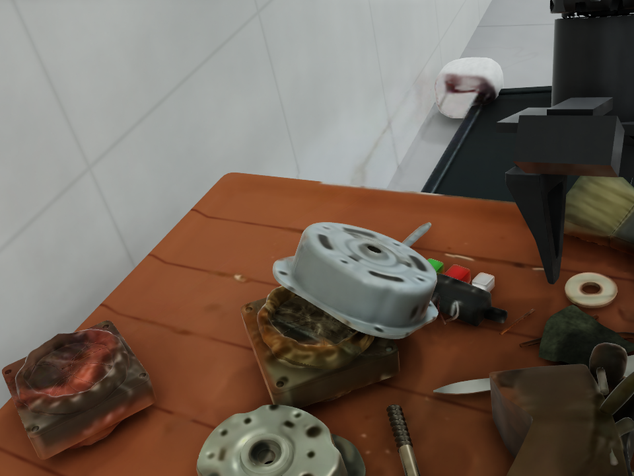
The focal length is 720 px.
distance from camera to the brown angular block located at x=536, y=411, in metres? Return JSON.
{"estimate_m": 0.320}

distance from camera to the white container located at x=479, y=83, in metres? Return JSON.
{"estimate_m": 1.300}

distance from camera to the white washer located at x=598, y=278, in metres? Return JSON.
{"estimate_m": 0.451}

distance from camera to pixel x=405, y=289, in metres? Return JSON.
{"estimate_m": 0.386}

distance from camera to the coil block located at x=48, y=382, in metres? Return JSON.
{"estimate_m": 0.423}

